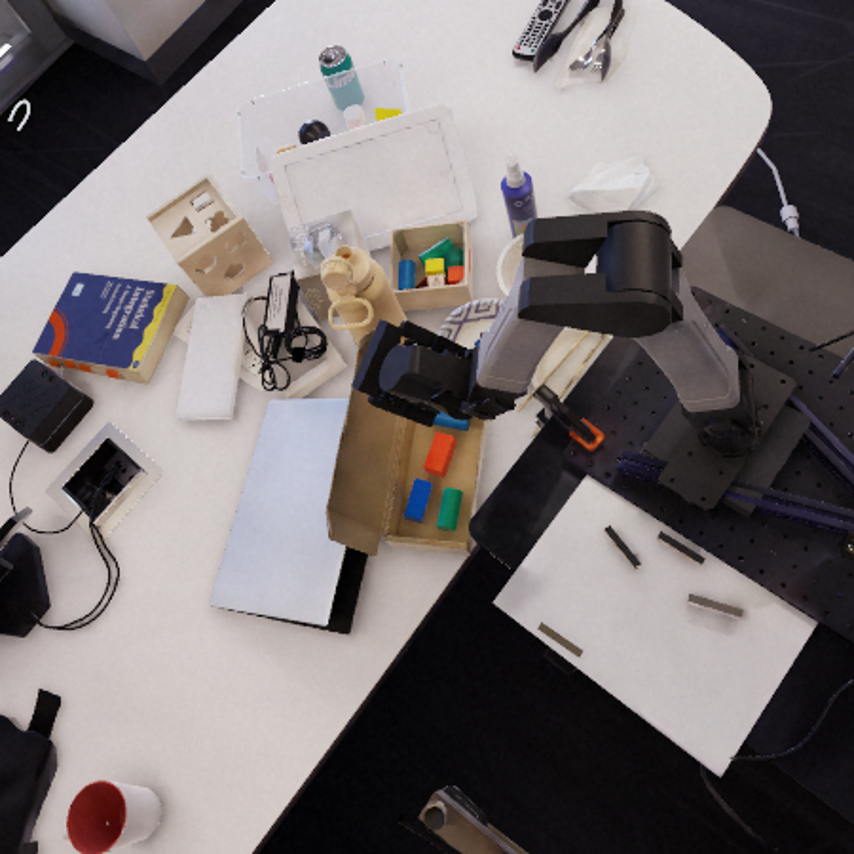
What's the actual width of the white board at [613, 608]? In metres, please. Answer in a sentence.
The white board at [613, 608] is approximately 0.20m in width.

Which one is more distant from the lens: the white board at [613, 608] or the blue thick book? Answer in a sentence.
Looking at the white board at [613, 608] and the blue thick book, the one further back is the blue thick book.

